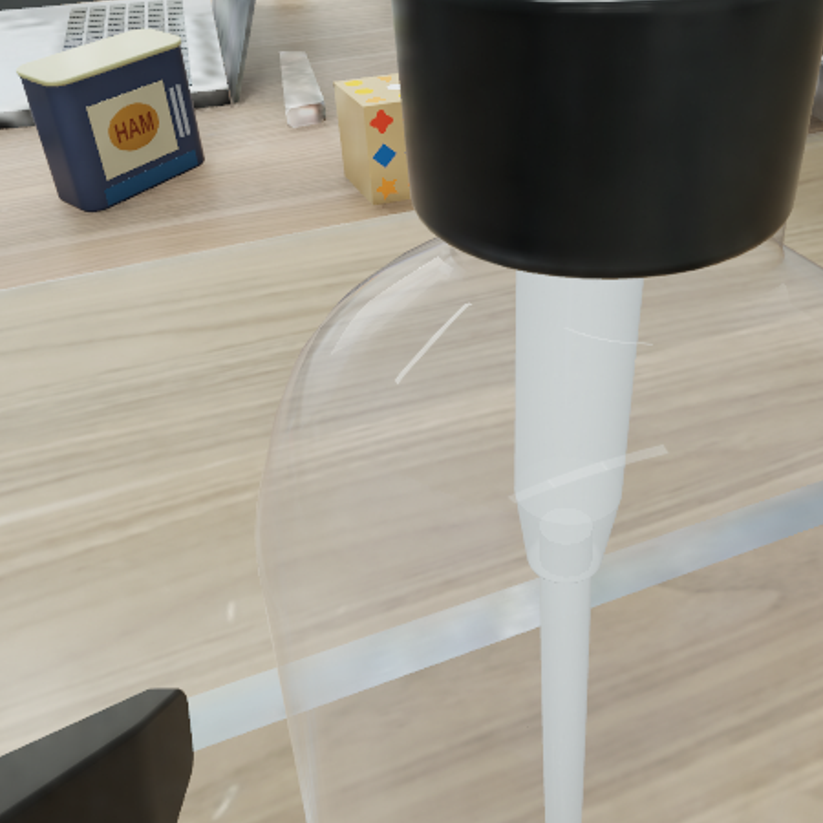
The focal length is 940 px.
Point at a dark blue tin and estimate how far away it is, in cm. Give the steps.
Location: (79, 101)
Edges: (94, 42), (141, 193)
Span in the image = √((141 - 94)² + (193 - 42)²) = 158 px
True span ≈ 9.2 cm
Distance = focal length × true span / span in the image = 940 × 9.2 / 158 = 54.7 cm
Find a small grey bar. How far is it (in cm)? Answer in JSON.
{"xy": [295, 63], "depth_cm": 75.6}
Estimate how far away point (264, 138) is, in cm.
66.2
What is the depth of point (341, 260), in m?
0.42
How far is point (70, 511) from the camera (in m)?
0.29
